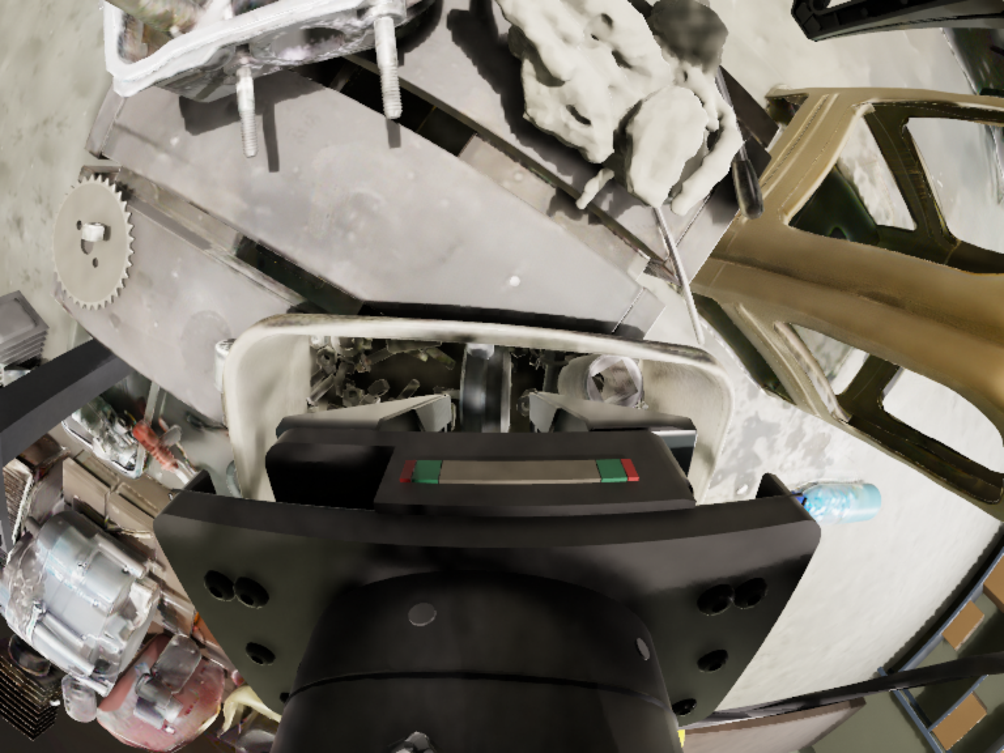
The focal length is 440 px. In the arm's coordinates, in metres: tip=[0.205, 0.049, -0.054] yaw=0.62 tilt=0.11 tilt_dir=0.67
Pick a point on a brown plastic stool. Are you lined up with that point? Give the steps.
Brown plastic stool: at (941, 330)
Spot straight below the gripper: (483, 370)
Error right in the picture ~ 0.296 m
Error up in the picture ~ 0.029 m
Picture right, in the arm's axes = (cos(yaw), sin(yaw)) = (cos(0.62), sin(0.62)) = (0.814, 0.581)
Picture up, in the arm's axes = (-sin(yaw), cos(yaw)) = (-0.581, 0.814)
Move = error right * picture right + error up * picture up = 0.296 * (0.814, 0.581) + 0.029 * (-0.581, 0.814) = (0.224, 0.196) m
New position = tip + move = (0.205, 0.049) + (0.224, 0.196) = (0.429, 0.245) m
Distance to move = sqrt(0.224**2 + 0.196**2) = 0.298 m
Lined up (within 0.02 m)? 0.298 >= 0.02, so no
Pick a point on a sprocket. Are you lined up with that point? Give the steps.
Sprocket: at (66, 247)
Spot straight below the gripper: (483, 370)
Error right in the picture ~ -0.222 m
Error up in the picture ~ 0.080 m
Picture right, in the arm's axes = (cos(yaw), sin(yaw)) = (cos(0.62), sin(0.62)) = (0.814, 0.581)
Picture up, in the arm's axes = (-sin(yaw), cos(yaw)) = (-0.581, 0.814)
Move = error right * picture right + error up * picture up = -0.222 * (0.814, 0.581) + 0.080 * (-0.581, 0.814) = (-0.227, -0.064) m
New position = tip + move = (0.205, 0.049) + (-0.227, -0.064) = (-0.022, -0.015) m
Distance to move = sqrt((-0.227)**2 + (-0.064)**2) = 0.236 m
Lined up (within 0.02 m)? 0.236 >= 0.02, so no
